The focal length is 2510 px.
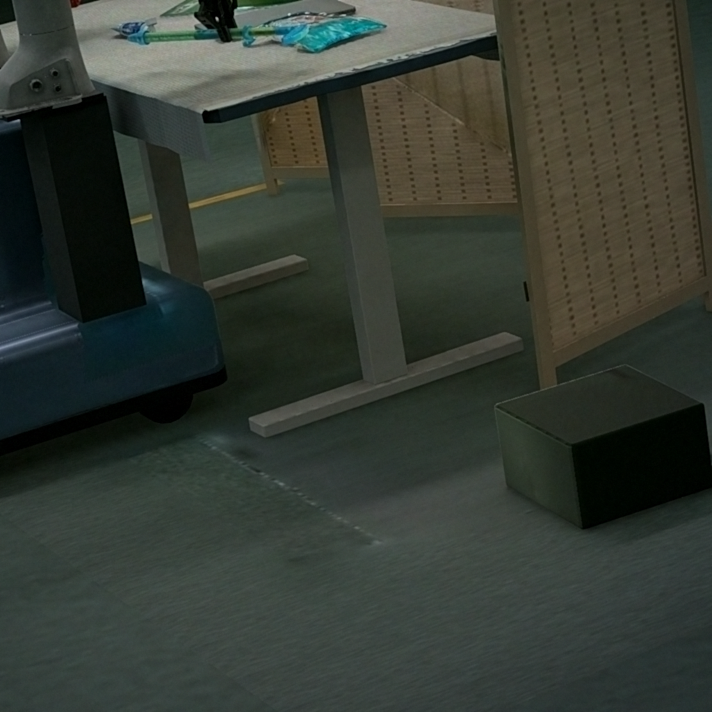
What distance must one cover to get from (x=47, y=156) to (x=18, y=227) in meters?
0.26

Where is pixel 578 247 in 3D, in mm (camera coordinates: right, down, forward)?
(446, -217, 5045)

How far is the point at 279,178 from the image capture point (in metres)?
6.85

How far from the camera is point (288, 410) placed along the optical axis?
5.09m

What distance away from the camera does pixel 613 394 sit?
4.50 m

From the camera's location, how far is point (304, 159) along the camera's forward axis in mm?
6790

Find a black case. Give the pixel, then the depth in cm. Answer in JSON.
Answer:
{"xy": [569, 449], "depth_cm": 430.1}

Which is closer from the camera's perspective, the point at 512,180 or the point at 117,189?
the point at 117,189

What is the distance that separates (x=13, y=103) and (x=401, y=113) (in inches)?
59.94

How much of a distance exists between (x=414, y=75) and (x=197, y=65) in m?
1.16

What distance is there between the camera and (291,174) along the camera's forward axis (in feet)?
22.39

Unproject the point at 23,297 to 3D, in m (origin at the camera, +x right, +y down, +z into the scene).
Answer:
(-0.683, -0.119, 5.155)

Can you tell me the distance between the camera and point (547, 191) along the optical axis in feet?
16.29

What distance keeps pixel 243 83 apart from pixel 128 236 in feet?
1.38

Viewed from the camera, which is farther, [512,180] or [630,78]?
[512,180]

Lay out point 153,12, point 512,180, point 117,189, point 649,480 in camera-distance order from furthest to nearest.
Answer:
point 512,180, point 153,12, point 117,189, point 649,480

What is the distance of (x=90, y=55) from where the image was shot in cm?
535.4

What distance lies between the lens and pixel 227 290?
603.4 centimetres
